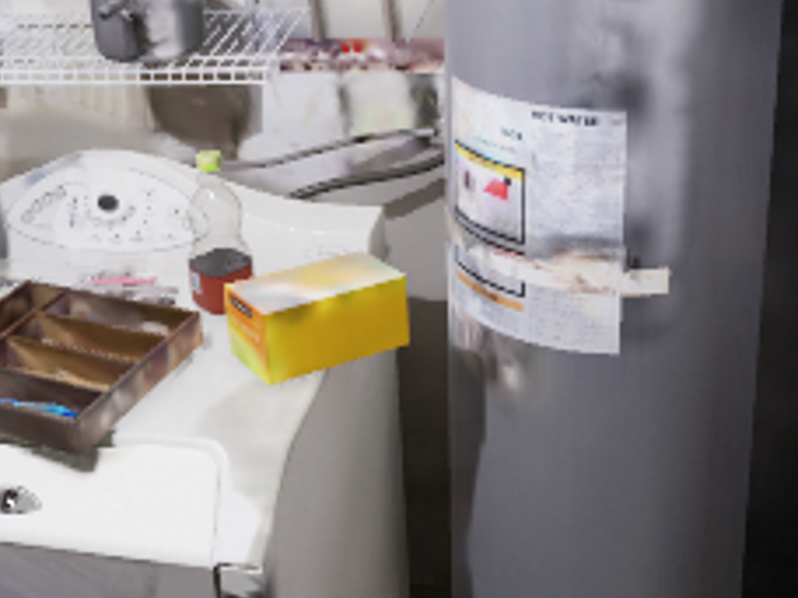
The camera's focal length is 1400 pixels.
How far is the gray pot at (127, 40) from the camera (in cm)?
215.6
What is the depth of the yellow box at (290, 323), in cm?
192.8
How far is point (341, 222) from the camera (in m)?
2.179
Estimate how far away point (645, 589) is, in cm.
209.6
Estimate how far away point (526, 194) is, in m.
1.928
